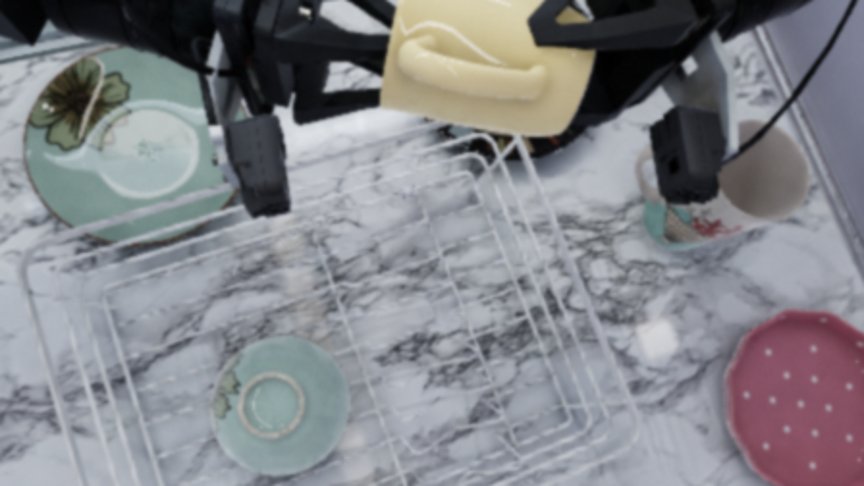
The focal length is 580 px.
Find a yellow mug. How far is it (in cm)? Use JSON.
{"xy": [429, 68], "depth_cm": 25.6}
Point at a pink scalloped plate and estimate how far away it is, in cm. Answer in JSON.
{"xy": [803, 425], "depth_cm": 60.4}
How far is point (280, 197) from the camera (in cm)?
30.4
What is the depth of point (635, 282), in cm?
61.3
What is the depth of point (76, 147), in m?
0.55
